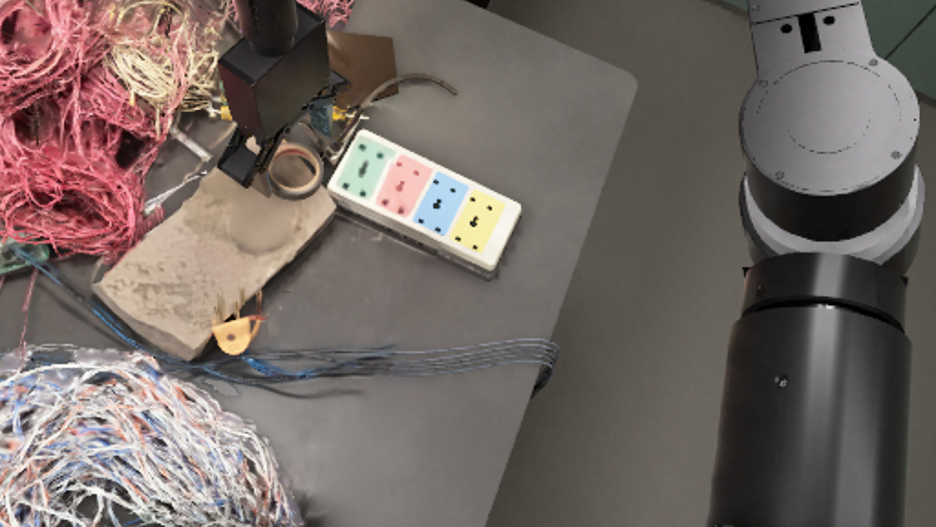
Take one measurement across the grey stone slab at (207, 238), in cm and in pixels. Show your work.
Physical size ≈ 11.7 cm
Edges: (179, 210), (259, 290)
Size in the image = √((259 - 179)² + (290 - 210)²) = 113 px
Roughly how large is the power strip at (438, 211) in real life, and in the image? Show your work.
Physical size ≈ 20.3 cm
Edges: (339, 164), (508, 245)
Size in the image = √((508 - 339)² + (245 - 164)²) = 187 px
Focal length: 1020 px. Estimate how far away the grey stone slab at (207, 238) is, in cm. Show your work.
Distance = focal length · physical size / size in the image = 1020 · 11.7 / 113 = 105.6 cm
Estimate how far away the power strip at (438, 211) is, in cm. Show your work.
Distance = focal length · physical size / size in the image = 1020 · 20.3 / 187 = 110.7 cm
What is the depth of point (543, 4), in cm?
221.0
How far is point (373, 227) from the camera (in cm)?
113.0
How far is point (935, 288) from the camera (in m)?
2.21
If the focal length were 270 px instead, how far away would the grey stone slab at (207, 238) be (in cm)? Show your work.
Distance = focal length · physical size / size in the image = 270 · 11.7 / 113 = 28.0 cm
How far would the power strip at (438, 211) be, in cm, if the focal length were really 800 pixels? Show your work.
Distance = focal length · physical size / size in the image = 800 · 20.3 / 187 = 86.8 cm
